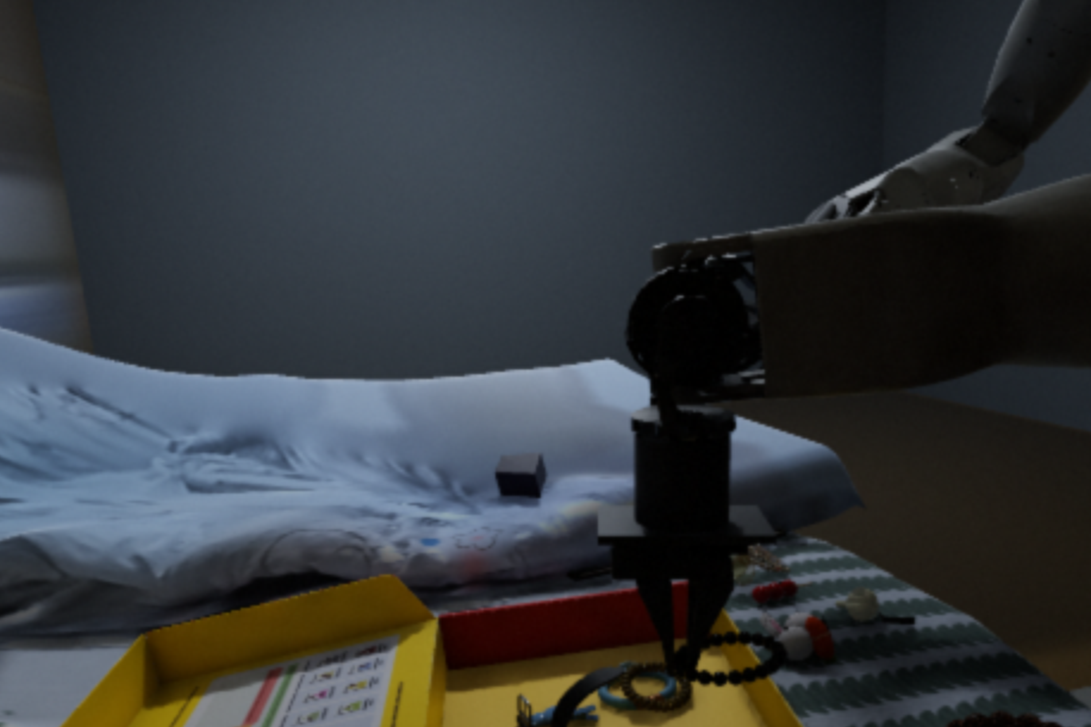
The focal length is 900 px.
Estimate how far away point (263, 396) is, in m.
1.81
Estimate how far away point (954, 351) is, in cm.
45.9
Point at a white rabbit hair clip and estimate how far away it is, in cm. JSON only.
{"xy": [808, 635], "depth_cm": 81.4}
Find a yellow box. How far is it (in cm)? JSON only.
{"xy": [377, 713], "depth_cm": 69.6}
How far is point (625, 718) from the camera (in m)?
0.74
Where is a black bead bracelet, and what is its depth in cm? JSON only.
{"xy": [703, 680], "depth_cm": 55.1}
